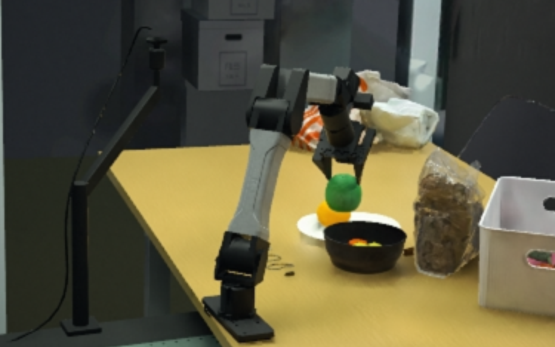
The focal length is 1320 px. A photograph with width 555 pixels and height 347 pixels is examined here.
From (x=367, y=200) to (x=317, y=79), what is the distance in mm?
701

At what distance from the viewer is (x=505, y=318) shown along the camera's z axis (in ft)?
8.034

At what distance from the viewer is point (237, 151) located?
3.577 metres

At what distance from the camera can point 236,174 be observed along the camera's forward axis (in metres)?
3.358

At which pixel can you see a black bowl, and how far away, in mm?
[339,254], 2633 mm

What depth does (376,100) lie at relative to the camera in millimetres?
3622

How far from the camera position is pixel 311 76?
2.491 m

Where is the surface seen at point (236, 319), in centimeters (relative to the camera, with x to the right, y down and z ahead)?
(-7.4, 25.9, 234.6)

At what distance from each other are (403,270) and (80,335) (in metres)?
0.662

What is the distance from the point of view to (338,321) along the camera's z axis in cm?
240.8

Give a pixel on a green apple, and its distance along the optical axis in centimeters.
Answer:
[347,197], 277.3 centimeters

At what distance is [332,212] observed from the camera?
2898mm

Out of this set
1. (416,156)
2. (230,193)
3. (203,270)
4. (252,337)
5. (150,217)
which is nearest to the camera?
(252,337)

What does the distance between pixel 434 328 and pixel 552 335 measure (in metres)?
0.211

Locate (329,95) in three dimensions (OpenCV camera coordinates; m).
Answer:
(0.101, -0.152, 2.574)

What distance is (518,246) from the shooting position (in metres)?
2.432

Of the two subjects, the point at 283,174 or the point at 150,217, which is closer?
the point at 150,217

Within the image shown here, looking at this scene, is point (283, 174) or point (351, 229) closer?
point (351, 229)

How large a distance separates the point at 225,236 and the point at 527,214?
29.86 inches
